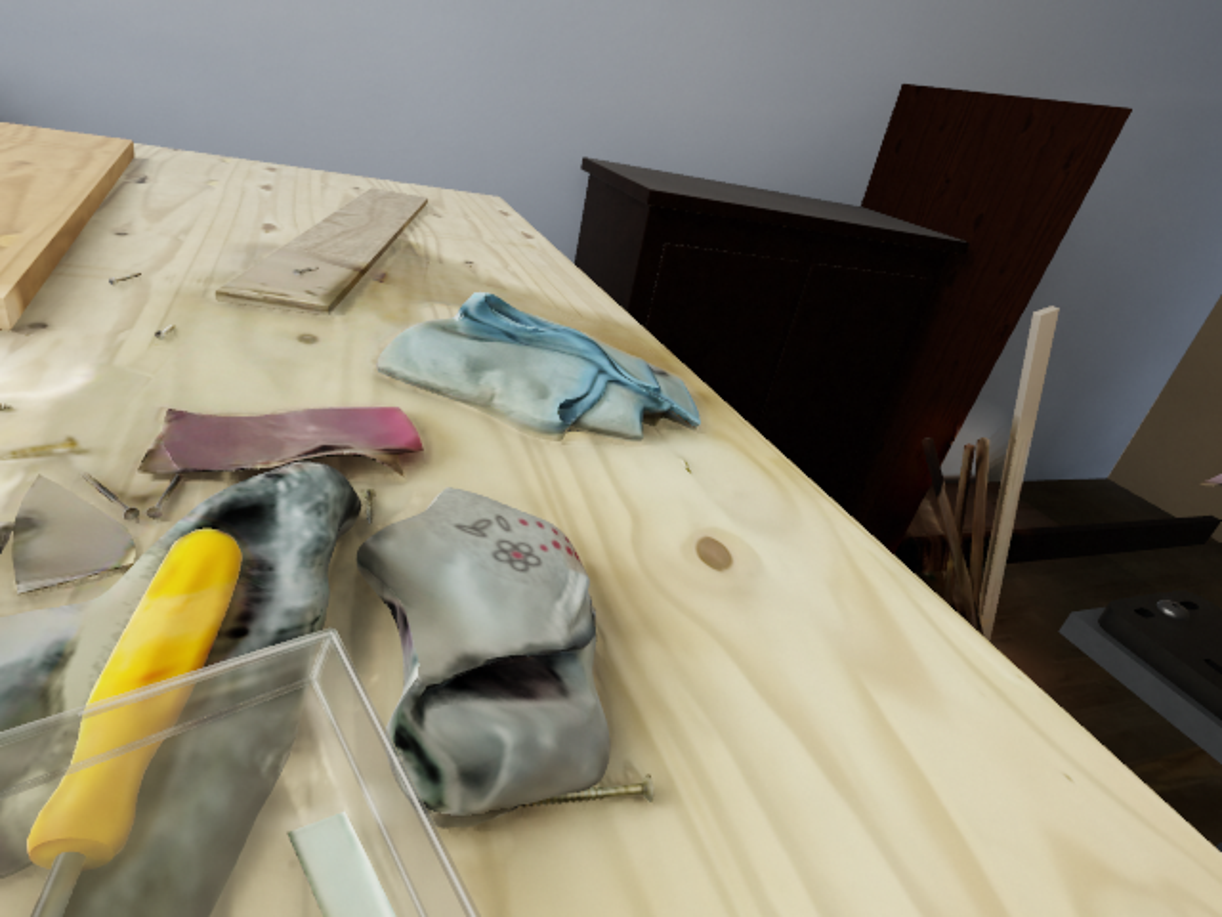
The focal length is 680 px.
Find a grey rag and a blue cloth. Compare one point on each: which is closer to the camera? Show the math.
Grey rag: pixel (505, 734), depth ≈ 16.5 cm
Blue cloth: pixel (514, 360), depth ≈ 38.7 cm
Depths: 16.5 < 38.7
Closer: grey rag
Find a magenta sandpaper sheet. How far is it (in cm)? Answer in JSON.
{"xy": [168, 451], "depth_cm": 27.8}
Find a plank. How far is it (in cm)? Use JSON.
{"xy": [344, 230], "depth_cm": 63.7}
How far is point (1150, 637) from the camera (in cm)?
28.9
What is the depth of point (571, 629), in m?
0.201
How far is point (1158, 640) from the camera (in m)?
0.287
